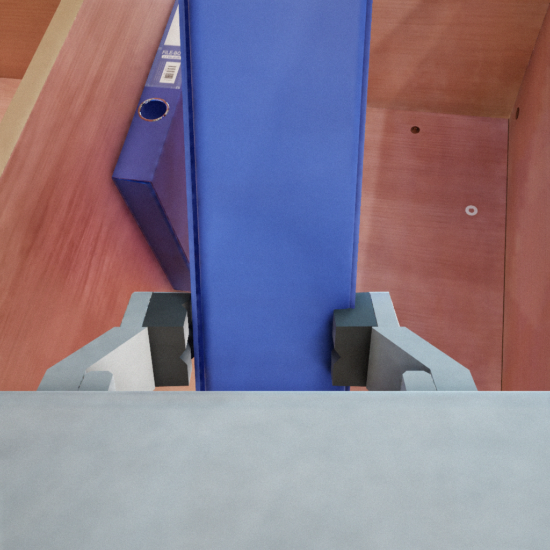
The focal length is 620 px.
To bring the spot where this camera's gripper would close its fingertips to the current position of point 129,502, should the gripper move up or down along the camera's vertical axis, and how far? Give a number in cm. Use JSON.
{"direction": "down", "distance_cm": 2.3}

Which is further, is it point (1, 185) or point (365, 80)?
point (1, 185)

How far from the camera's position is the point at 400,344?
0.134 metres

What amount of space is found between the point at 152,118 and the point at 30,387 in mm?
297

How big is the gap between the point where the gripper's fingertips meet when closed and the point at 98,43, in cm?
42.0

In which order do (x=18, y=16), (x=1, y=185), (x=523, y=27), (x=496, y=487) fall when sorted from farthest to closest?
(x=18, y=16) > (x=523, y=27) > (x=1, y=185) > (x=496, y=487)

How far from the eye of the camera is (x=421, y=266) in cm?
75.3

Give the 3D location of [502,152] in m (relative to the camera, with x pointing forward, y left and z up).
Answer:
(0.820, -0.299, 0.161)

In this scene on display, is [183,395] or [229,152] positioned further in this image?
[229,152]

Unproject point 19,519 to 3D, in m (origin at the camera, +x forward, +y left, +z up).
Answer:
(0.086, 0.035, -0.034)

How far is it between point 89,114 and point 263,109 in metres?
0.417

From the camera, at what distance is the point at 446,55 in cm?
77.1

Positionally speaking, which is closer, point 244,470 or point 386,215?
point 244,470

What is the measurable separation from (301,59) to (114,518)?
0.295 ft

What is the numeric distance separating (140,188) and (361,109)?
0.458 metres

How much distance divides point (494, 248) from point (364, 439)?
706 mm

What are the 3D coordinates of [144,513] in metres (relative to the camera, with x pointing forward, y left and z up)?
(0.087, 0.018, -0.033)

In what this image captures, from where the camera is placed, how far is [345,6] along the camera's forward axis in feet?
0.398

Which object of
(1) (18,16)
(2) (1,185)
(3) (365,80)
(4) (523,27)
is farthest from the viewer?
(1) (18,16)

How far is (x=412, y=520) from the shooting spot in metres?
0.086

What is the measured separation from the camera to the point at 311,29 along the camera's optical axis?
12.3cm

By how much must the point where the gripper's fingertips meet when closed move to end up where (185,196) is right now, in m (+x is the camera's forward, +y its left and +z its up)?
(0.486, 0.089, 0.091)

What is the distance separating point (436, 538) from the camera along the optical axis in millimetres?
84

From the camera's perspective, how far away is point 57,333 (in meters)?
0.500

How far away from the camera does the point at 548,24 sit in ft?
2.225

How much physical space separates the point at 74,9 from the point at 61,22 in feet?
0.051

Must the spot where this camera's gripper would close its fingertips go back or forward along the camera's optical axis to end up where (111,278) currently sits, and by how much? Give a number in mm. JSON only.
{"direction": "forward", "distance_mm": 425}
